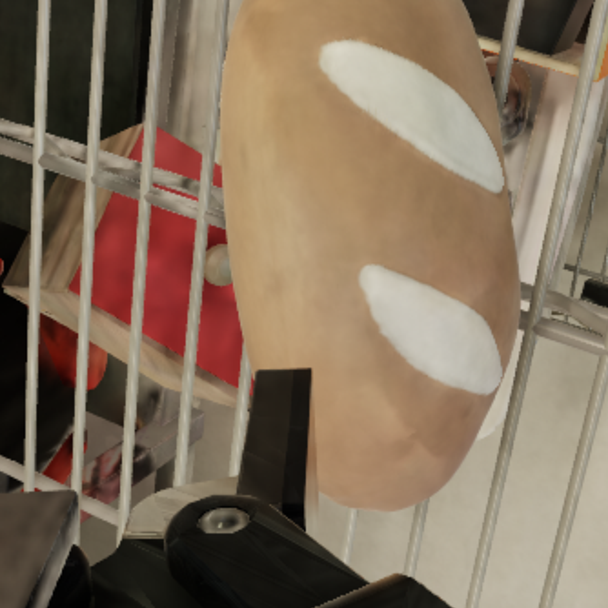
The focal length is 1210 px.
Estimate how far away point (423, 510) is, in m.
0.338
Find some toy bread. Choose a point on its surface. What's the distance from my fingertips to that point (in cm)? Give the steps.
Where the fingertips would meet: pixel (587, 396), depth ≈ 16.8 cm
Toy bread: pixel (419, 328), depth ≈ 26.0 cm
Forward = object depth - fingertip depth = 26.0 - 16.8 = 9.2 cm
Right of the fingertips ≈ -1.4 cm
Down from the fingertips ≈ -0.4 cm
Distance = √(forward² + right² + down²) = √(9.2² + (-1.4)² + (-0.4)²) = 9.3 cm
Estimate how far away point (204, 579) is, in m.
0.107
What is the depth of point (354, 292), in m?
0.255
